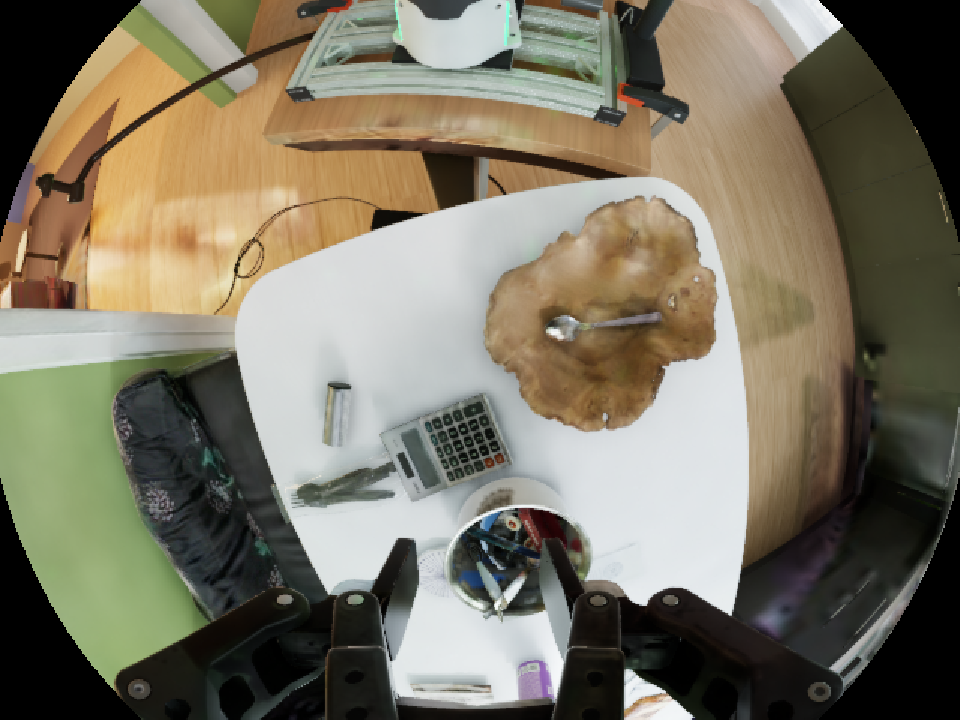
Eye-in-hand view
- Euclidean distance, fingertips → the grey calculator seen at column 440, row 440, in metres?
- 0.309m
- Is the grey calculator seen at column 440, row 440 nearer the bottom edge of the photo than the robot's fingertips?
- no
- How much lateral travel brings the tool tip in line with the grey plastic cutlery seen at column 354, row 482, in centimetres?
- left 17.0cm
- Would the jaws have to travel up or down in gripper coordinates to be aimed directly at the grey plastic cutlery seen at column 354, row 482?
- down
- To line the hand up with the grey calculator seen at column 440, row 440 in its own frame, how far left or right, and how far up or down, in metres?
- left 0.049m / down 0.020m
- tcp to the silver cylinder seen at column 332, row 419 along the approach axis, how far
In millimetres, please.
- 288mm
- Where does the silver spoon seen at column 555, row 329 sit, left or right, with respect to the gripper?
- right
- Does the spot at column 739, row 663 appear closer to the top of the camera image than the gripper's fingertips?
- no
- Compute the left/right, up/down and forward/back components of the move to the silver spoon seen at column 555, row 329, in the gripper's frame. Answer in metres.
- right 0.093m / up 0.118m / forward 0.290m
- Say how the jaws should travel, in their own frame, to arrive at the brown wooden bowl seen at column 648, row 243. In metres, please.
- right 0.211m / up 0.224m / forward 0.253m
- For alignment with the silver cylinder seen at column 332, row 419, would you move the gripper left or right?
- left
